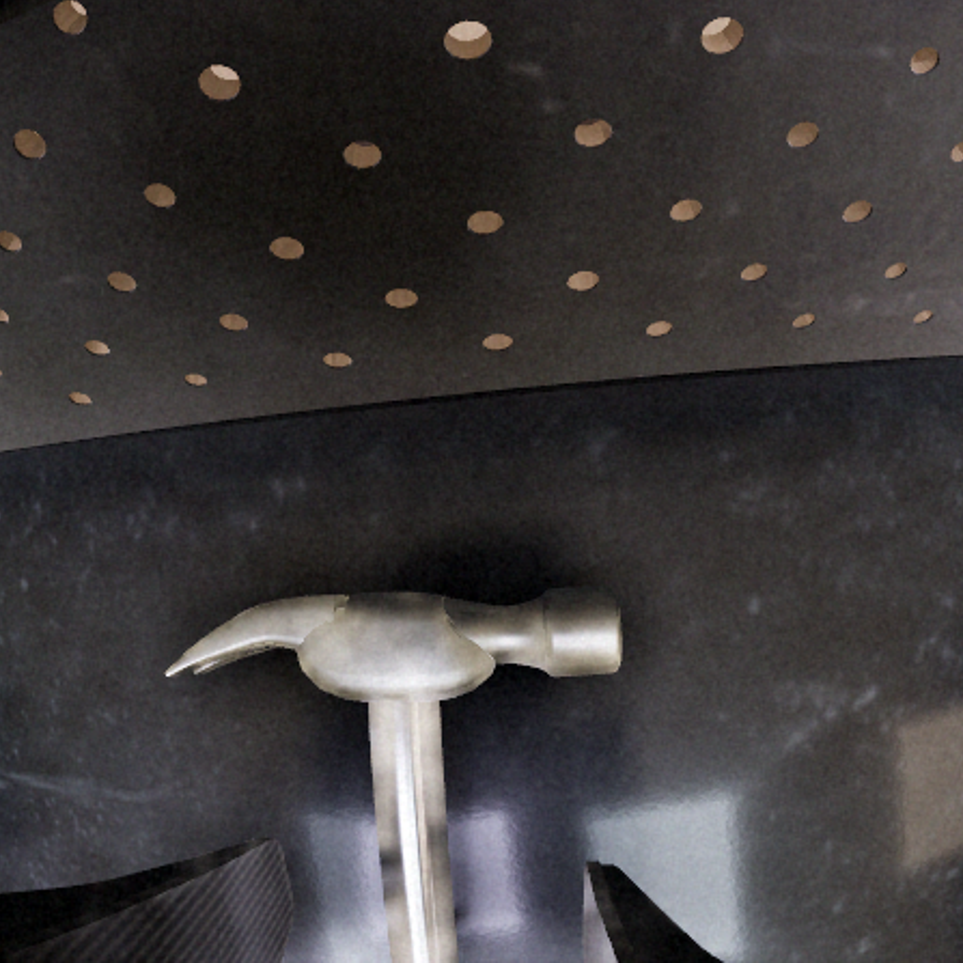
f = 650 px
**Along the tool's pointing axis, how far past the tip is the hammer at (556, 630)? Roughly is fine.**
That'd be 1 centimeter.

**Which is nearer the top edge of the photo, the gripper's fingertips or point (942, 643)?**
Point (942, 643) is closer to the top edge than the gripper's fingertips.

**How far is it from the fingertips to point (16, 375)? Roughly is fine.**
11 centimeters in a straight line.

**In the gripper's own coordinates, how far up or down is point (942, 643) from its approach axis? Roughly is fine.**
Move 3 centimeters up.

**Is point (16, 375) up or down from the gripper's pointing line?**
You'd move up.

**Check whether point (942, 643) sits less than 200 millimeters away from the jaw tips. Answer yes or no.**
Yes.

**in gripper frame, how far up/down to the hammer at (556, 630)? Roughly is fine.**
The gripper should go 4 centimeters up.

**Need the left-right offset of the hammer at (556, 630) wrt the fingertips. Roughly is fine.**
That's 2 centimeters right.

